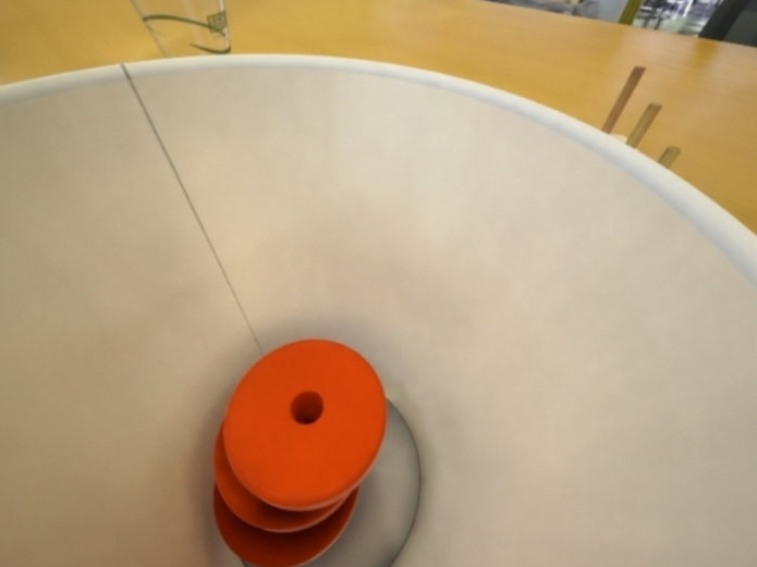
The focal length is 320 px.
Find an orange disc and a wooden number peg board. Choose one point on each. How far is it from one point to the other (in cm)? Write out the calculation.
Orange disc: at (255, 453), depth ≈ 6.7 cm
Wooden number peg board: at (627, 90), depth ≈ 22.5 cm
Difference across the image ≈ 26.4 cm
Depth difference = 22.5 - 6.7 = 15.8 cm
Straight-line distance = √(difference across the image² + depth difference²) = √(26.4² + 15.8²) = 30.8 cm
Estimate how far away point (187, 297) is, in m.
0.071
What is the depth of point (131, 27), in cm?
57.1
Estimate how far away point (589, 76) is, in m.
0.394
